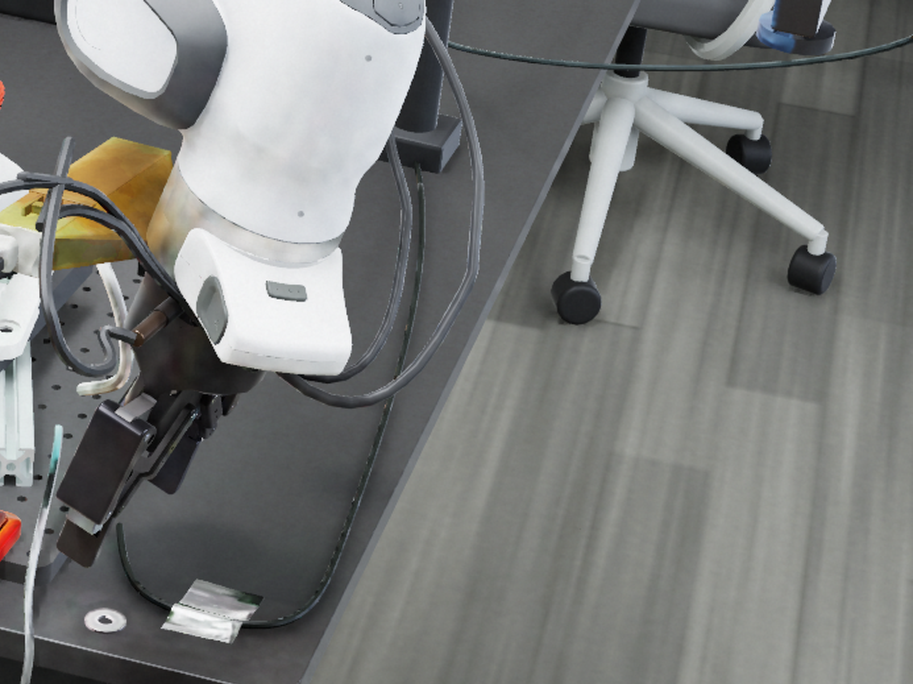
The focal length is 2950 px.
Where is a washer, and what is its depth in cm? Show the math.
Position in the image: (116, 617)
Endpoints: (84, 620), (126, 620)
Apparent size = 126 - 84 = 42 px
Real size ≈ 2.3 cm
Depth = focal length × real size / apparent size = 2950 × 2.3 / 42 = 161.5 cm
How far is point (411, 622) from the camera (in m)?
3.256
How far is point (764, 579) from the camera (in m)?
3.425
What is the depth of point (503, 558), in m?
3.397
